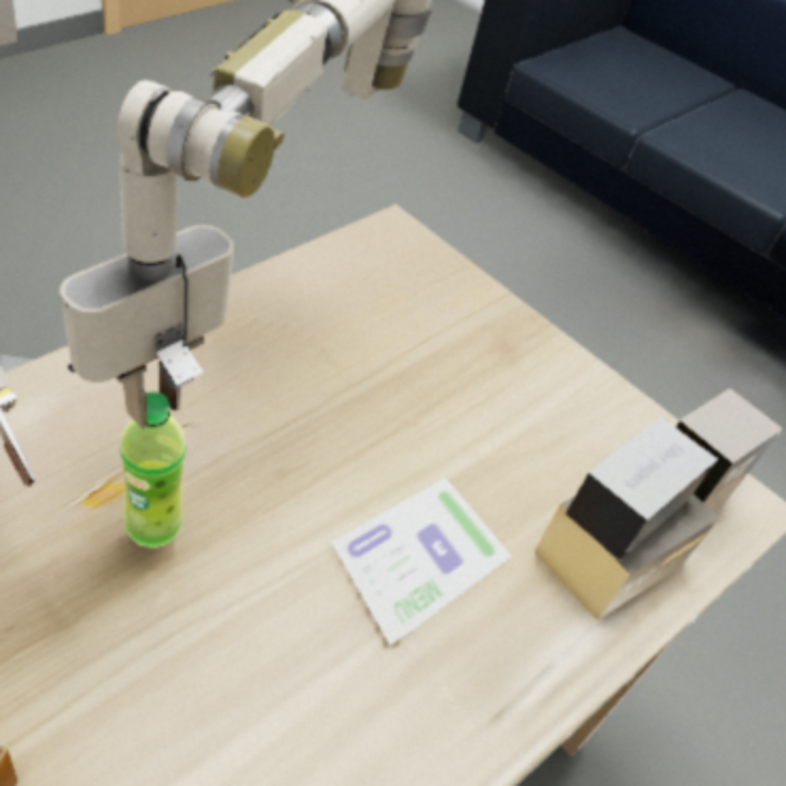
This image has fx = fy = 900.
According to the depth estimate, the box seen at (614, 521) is 92.8 cm from the camera.
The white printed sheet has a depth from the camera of 104.3 cm.
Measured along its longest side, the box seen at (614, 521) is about 15.0 cm.
